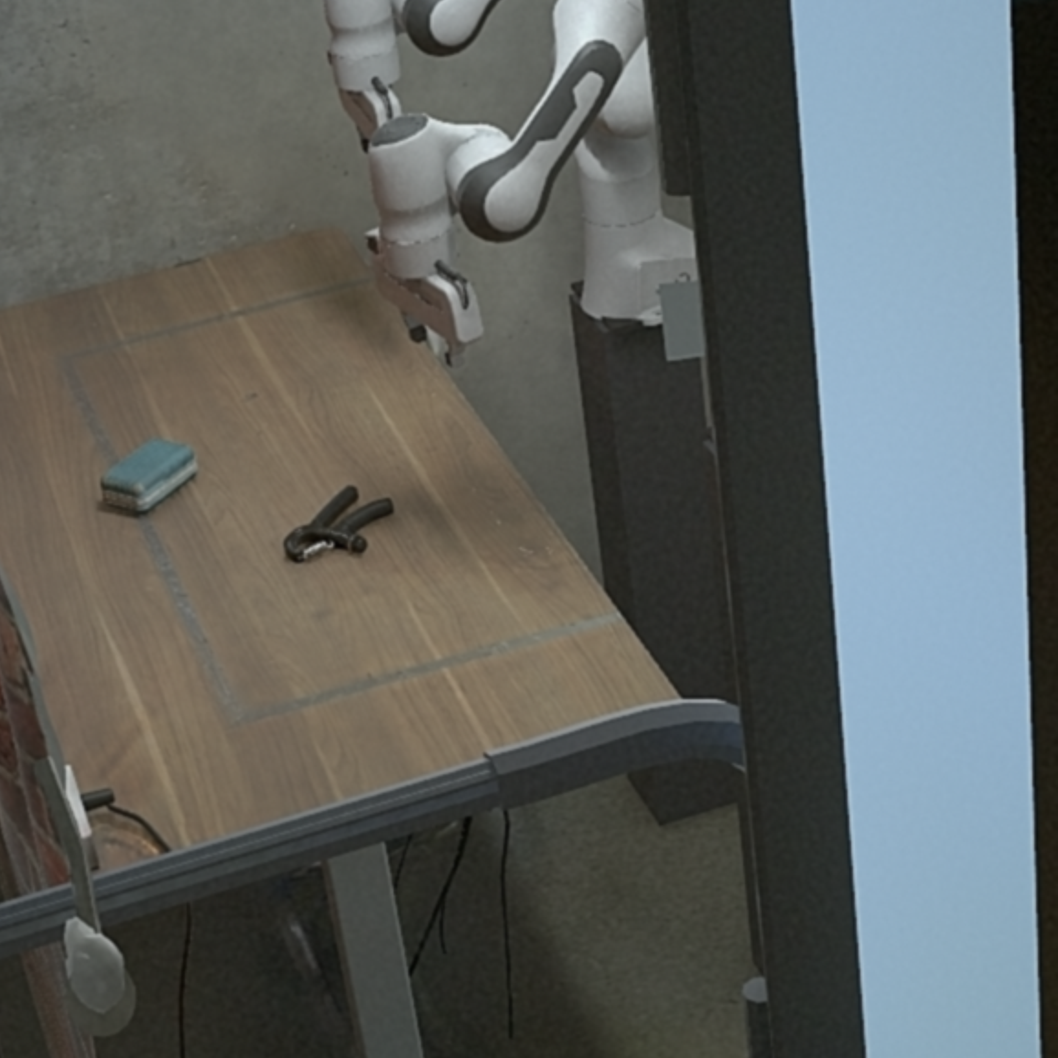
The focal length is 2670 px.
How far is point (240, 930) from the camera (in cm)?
407.9
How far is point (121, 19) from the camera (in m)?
3.93
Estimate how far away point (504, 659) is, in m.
3.05
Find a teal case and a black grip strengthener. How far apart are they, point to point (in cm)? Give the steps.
Teal case: at (132, 485), depth ≈ 343.0 cm
Black grip strengthener: at (357, 520), depth ≈ 333.4 cm
Gap in the image plane ≈ 29.7 cm
Depth gap = 343.0 - 333.4 = 9.6 cm
Distance = √(gap in the image plane² + depth gap²) = √(29.7² + 9.6²) = 31.2 cm
